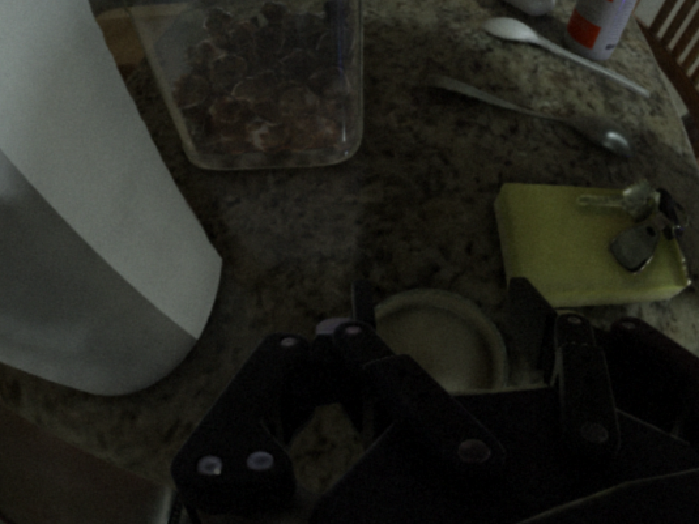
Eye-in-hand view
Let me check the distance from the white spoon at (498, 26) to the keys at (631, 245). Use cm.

About 23 cm

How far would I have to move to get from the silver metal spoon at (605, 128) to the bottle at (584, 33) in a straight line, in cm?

About 12 cm

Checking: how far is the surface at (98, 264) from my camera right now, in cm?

About 13 cm

